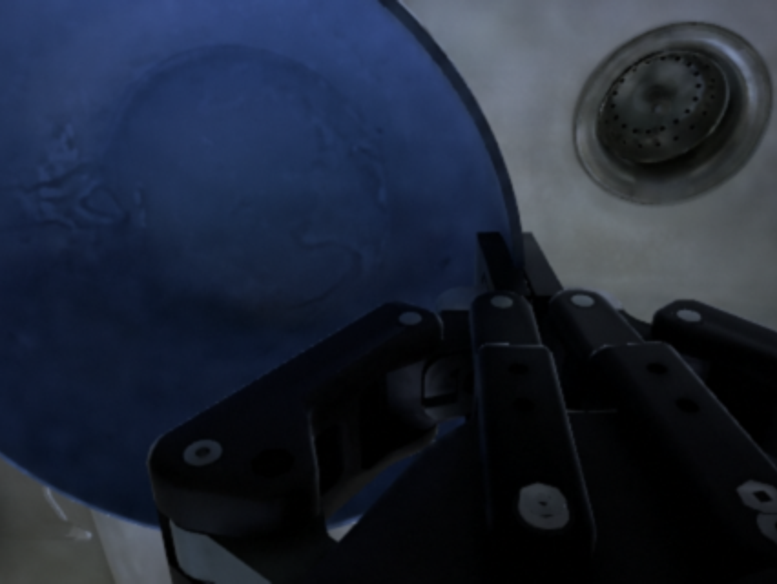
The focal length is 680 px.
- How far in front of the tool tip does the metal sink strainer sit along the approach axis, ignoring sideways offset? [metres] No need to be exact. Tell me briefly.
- About 0.27 metres, forward only.
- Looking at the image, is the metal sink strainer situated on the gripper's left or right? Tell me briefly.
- Right, I think.
